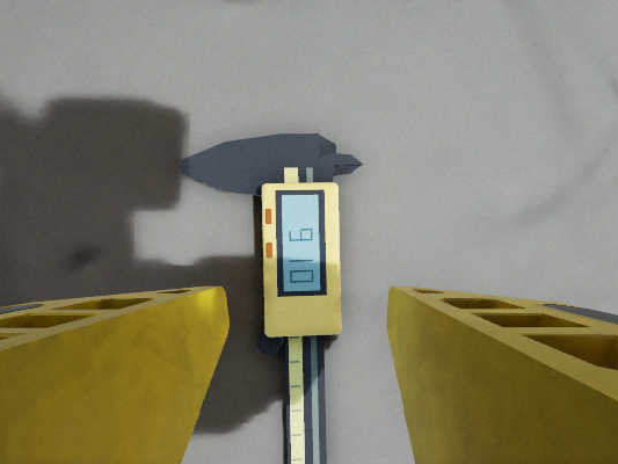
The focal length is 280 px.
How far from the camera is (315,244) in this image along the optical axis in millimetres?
108

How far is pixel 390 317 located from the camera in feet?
0.243

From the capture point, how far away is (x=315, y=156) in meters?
0.114

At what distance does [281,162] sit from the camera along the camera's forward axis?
4.53 inches

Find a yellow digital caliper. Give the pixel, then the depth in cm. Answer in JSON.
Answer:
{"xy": [314, 277], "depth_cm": 10.8}

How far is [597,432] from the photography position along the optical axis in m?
0.017

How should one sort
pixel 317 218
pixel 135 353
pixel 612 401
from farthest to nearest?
pixel 317 218, pixel 135 353, pixel 612 401

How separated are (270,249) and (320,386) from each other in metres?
0.060

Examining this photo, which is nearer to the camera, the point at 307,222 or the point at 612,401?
the point at 612,401

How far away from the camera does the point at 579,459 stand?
1.9 centimetres

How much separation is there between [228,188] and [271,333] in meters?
0.060

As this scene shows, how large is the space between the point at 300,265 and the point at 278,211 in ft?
0.073

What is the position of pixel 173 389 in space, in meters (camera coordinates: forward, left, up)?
(0.056, 0.026, -0.030)

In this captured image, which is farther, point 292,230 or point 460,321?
point 292,230

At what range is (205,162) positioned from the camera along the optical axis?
116 millimetres

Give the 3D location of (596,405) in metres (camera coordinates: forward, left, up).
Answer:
(0.017, -0.020, -0.012)

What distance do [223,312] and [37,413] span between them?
0.150 feet

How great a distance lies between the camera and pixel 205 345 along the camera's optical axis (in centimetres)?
6.9
